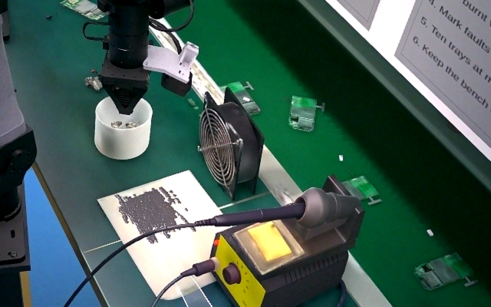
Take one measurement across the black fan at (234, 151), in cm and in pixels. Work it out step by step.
Actual span ≈ 14.4 cm
Endpoints: (203, 103), (256, 183)
Span in the image = sqrt((256 - 203)^2 + (183 - 103)^2) = 96 px
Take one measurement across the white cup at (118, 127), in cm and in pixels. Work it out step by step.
Actual span ≈ 8.4 cm
Endpoints: (95, 127), (150, 129)
Span in the image = sqrt((150 - 95)^2 + (129 - 127)^2) = 55 px
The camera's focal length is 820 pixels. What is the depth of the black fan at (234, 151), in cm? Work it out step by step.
Depth = focal length * actual span / span in the image = 820 * 14.4 / 96 = 123.0 cm
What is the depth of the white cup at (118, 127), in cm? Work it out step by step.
Depth = focal length * actual span / span in the image = 820 * 8.4 / 55 = 125.2 cm
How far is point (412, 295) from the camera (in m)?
1.178
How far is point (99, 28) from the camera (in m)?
1.527
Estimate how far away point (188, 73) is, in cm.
119.7
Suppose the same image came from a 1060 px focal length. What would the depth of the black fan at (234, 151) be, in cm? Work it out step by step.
Depth = focal length * actual span / span in the image = 1060 * 14.4 / 96 = 159.0 cm
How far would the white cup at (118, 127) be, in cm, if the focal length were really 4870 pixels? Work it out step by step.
Depth = focal length * actual span / span in the image = 4870 * 8.4 / 55 = 743.8 cm
